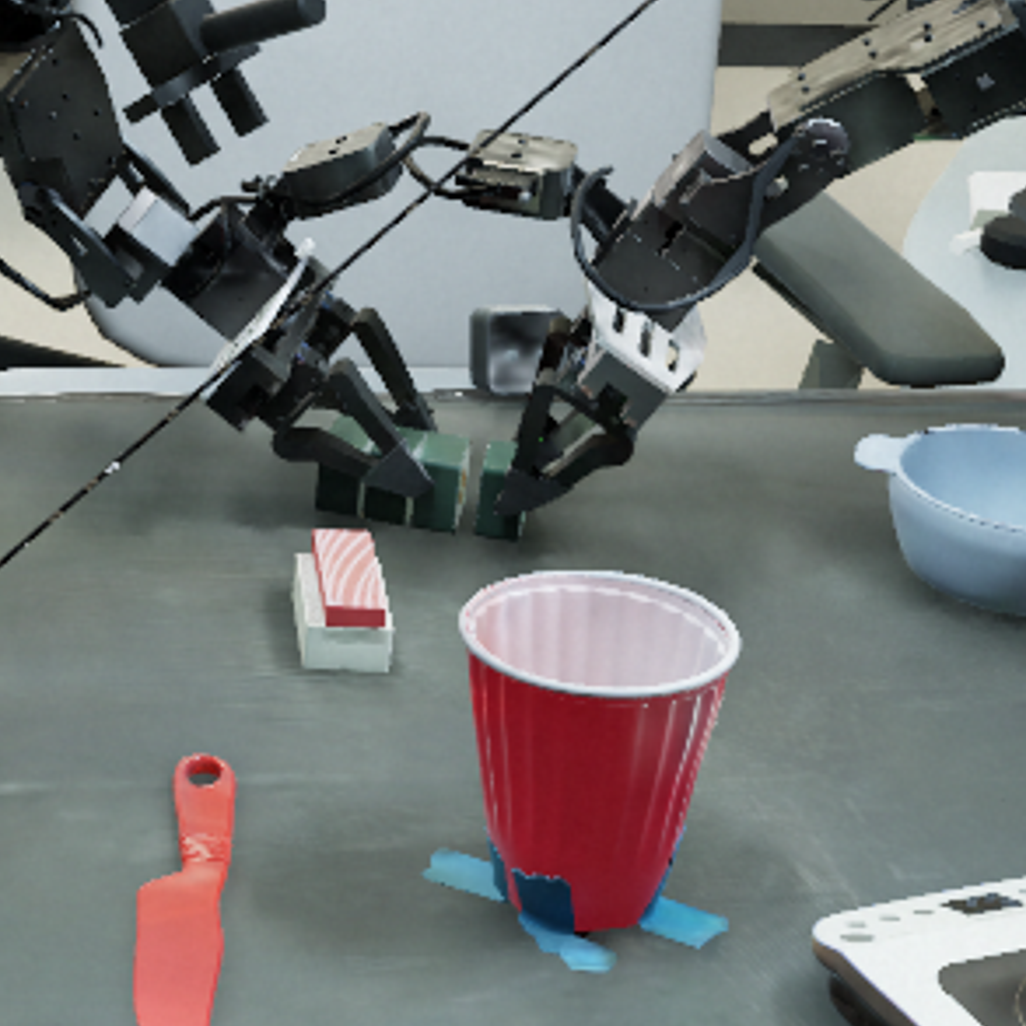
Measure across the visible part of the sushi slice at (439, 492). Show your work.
True size ≈ 4.8 cm
Edges: (435, 531), (446, 434)
Apparent size = √((446 − 435)² + (531 − 434)²) = 98 px
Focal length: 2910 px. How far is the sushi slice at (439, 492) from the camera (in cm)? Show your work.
Depth = focal length × true size / apparent size = 2910 × 4.8 / 98 = 142.5 cm
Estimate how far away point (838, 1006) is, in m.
1.04
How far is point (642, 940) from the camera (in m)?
1.08
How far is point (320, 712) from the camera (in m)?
1.23
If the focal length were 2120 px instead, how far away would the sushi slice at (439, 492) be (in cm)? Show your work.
Depth = focal length × true size / apparent size = 2120 × 4.8 / 98 = 103.8 cm
